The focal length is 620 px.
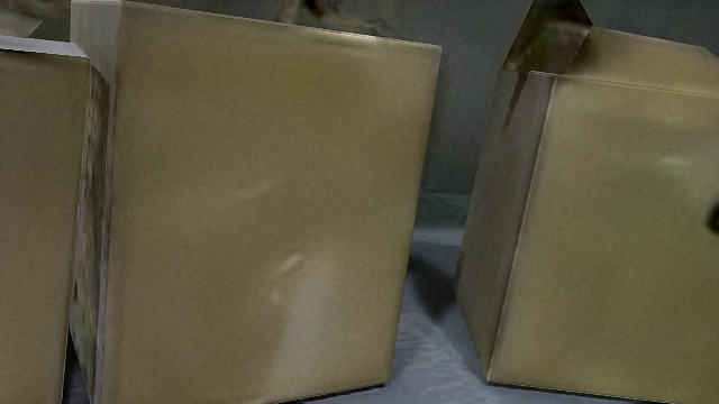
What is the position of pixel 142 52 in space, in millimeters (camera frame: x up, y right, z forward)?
(36, -52, 149)

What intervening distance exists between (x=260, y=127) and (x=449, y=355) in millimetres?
132

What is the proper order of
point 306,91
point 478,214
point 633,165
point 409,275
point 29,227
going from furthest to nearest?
point 409,275, point 478,214, point 633,165, point 306,91, point 29,227

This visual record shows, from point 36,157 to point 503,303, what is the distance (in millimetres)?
155

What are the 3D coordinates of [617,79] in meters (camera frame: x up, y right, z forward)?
(0.041, 0.086, 0.207)

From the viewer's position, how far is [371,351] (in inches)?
8.28

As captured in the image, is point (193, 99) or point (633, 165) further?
point (633, 165)

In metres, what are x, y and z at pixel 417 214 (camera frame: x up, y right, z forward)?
(-0.010, 0.043, 0.464)

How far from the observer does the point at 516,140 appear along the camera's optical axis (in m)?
0.24

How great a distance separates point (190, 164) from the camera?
0.16 m

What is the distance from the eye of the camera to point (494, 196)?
0.844 ft

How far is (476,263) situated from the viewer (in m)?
0.27

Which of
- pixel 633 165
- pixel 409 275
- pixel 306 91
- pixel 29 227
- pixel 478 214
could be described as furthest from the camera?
pixel 409 275

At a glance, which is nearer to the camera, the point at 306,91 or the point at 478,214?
the point at 306,91

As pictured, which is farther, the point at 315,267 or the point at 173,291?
the point at 315,267

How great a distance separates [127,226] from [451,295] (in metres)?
0.19

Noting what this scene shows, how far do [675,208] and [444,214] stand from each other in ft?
0.87

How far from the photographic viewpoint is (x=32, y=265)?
0.15 metres

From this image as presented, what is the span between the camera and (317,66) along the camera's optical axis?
172mm

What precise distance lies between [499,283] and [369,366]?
0.190 ft

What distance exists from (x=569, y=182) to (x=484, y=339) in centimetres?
6.9

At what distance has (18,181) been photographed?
0.15m

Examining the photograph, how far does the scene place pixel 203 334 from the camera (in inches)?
7.00
